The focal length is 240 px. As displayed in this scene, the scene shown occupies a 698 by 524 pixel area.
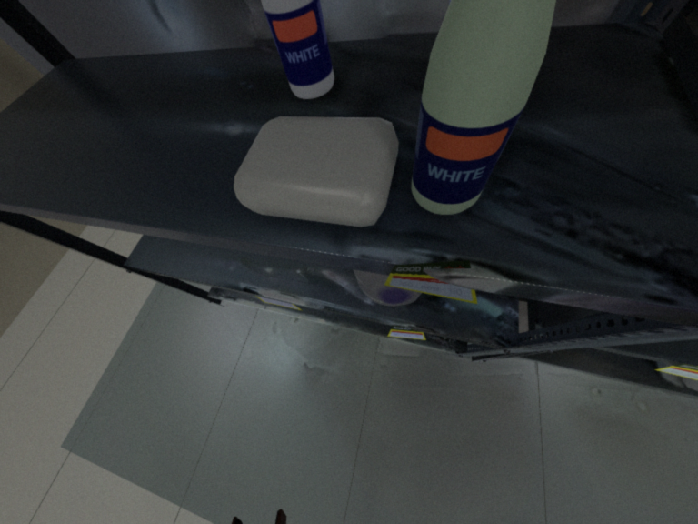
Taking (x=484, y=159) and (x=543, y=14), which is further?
(x=484, y=159)

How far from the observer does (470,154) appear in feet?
0.557

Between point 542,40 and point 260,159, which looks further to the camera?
point 260,159

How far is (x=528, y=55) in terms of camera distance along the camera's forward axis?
0.123m

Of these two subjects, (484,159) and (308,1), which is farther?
(308,1)

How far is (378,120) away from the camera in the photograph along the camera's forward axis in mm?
239

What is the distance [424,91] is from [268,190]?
0.151 meters

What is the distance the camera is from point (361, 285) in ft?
1.844

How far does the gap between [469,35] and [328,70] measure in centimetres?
27.9

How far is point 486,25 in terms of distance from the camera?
116mm

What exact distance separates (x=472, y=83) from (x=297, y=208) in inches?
6.30

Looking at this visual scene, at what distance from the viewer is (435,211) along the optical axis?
23.5 centimetres

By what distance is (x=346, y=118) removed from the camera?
0.251 m

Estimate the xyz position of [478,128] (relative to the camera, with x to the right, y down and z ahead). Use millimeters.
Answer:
(83, -85, 152)

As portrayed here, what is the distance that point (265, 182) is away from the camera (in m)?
0.228

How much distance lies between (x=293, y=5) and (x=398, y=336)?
0.621m

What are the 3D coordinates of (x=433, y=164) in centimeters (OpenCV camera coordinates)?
(6.7, -7.8, 19.0)
